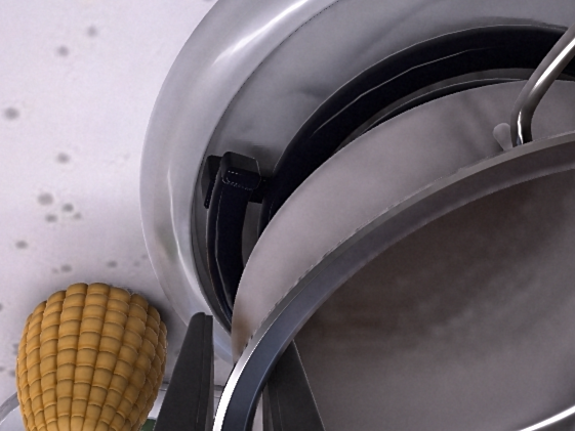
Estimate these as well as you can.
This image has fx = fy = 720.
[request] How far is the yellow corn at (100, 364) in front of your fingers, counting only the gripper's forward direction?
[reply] About 3.1 cm
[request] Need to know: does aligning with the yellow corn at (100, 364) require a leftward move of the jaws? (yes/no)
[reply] Yes
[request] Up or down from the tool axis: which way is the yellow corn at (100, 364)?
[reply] Down
